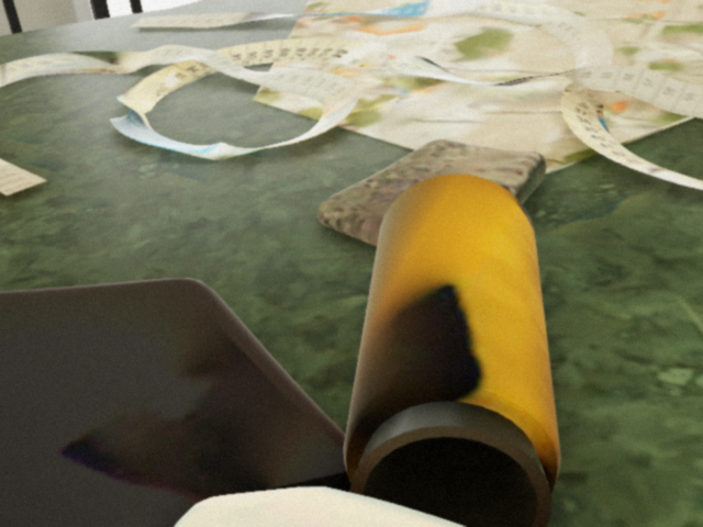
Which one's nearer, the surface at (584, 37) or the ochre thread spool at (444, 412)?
The ochre thread spool at (444, 412).

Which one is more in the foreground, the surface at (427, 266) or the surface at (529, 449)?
The surface at (529, 449).

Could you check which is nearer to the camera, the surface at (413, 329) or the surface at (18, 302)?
The surface at (413, 329).

